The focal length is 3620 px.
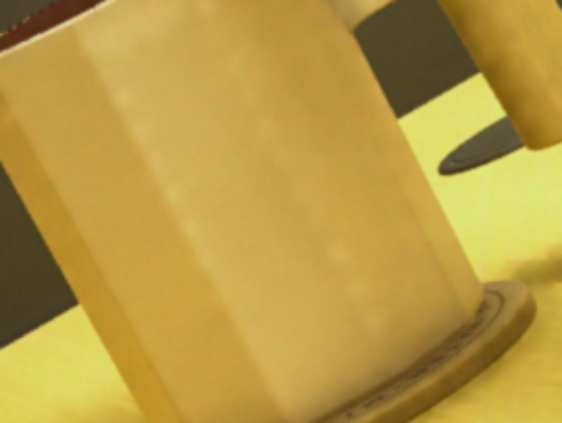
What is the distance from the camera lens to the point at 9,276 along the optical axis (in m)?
1.162

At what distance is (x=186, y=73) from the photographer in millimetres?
773

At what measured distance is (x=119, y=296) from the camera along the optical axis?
0.792m

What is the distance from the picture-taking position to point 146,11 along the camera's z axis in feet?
2.529

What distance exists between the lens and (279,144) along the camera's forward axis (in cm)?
77.8

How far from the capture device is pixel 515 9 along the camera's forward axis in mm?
808

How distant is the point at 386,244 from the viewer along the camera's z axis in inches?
31.13

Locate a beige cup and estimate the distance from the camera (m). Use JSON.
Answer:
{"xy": [123, 128], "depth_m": 0.774}

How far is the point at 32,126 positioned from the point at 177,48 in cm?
3.8

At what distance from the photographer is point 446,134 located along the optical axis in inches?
43.78

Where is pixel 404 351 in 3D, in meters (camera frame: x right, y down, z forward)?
(0.027, 0.030, 0.789)

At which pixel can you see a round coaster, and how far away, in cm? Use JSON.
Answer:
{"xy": [488, 328], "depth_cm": 79.5}

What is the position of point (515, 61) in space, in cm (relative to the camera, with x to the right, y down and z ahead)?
(5.2, -3.4, 81.0)
